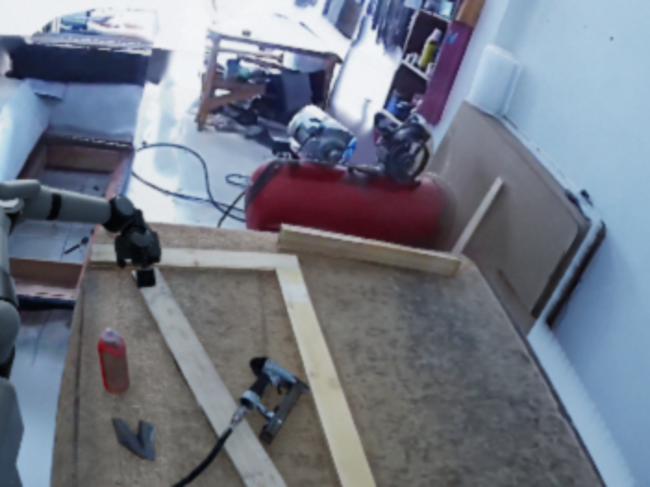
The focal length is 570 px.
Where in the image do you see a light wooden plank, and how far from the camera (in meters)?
(162,306), 1.470 meters

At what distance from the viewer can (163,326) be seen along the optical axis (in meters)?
1.409

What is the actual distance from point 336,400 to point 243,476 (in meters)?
0.330

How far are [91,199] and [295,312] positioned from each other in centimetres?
70.6

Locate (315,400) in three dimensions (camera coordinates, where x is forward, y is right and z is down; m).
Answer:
(1.330, -0.023, 0.377)

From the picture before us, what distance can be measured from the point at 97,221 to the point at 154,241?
9.18 inches

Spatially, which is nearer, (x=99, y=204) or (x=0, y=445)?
(x=0, y=445)

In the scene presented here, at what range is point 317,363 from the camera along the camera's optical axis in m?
1.438

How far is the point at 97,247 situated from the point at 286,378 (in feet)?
2.363

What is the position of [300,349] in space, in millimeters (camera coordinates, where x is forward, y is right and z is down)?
(1469, -63, 275)

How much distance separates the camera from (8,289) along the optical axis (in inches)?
29.17

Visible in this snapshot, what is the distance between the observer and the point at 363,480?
1.166m

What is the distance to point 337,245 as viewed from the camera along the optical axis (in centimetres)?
190.0

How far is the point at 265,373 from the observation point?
133.0cm

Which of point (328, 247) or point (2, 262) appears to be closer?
point (2, 262)

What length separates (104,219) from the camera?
42.95 inches

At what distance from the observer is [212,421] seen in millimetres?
1202

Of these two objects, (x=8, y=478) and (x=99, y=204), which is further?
(x=99, y=204)
